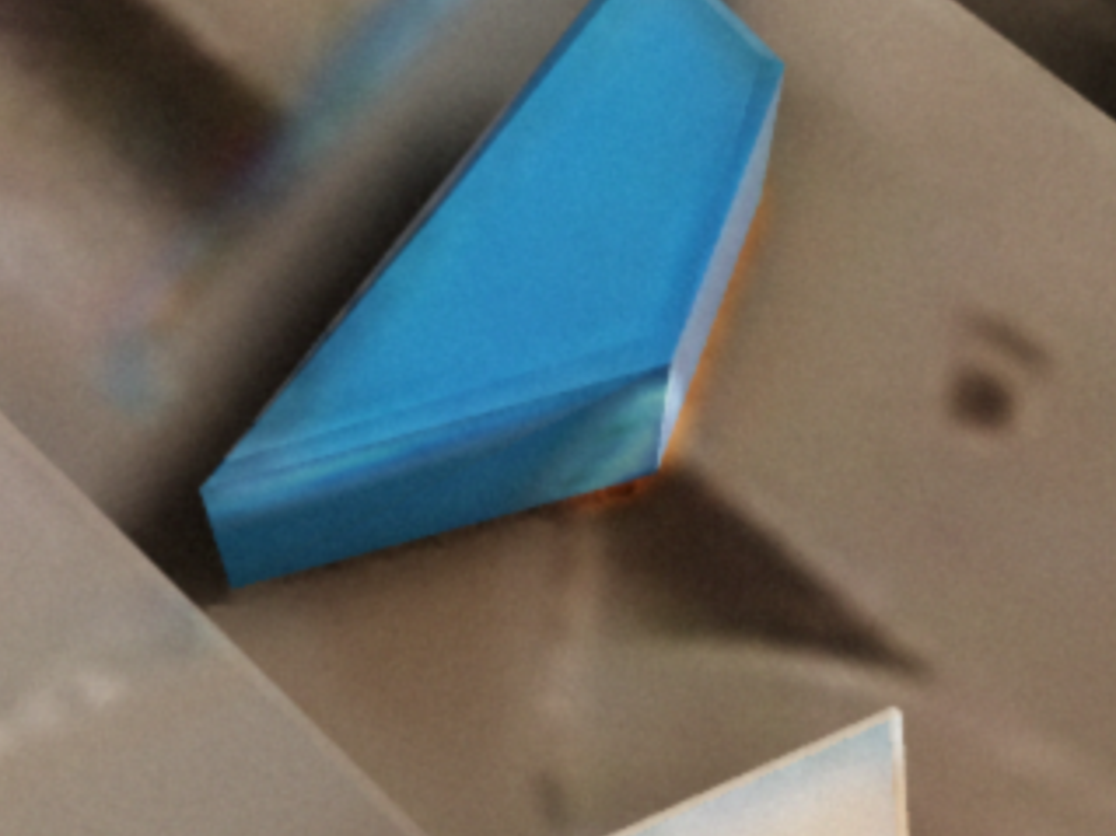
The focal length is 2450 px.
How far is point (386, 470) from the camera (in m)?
0.157
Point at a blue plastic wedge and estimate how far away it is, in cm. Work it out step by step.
Pixel: (638, 162)
Edge pixels: (368, 552), (771, 49)
Apparent size = sqrt((771 - 368)^2 + (552 - 49)^2) = 645 px
Real size: about 4.3 cm
Distance from the camera = focal length * real size / apparent size = 2450 * 4.3 / 645 = 16.3 cm
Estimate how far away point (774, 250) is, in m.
0.180
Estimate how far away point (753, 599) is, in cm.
16.9
